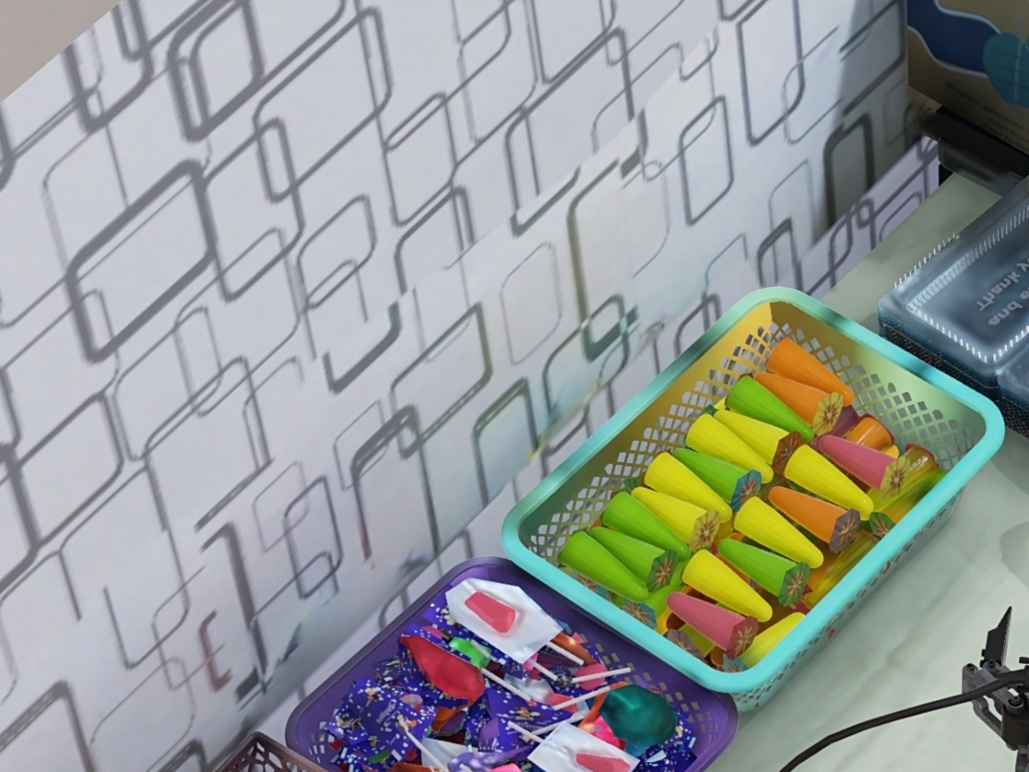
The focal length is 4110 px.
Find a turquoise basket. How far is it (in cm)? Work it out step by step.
Pixel: (565, 478)
Edge pixels: (651, 380), (869, 597)
Size in the image = √((869 − 651)² + (597 − 380)²) = 308 px
Actual size ≈ 22.7 cm
Distance from the camera = focal length × actual size ÷ size in the image = 4110 × 22.7 ÷ 308 = 302.9 cm
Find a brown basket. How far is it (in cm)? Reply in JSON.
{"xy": [284, 756], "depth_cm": 282.7}
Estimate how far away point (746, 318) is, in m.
3.024
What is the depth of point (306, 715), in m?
2.852
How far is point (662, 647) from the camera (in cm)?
282.9
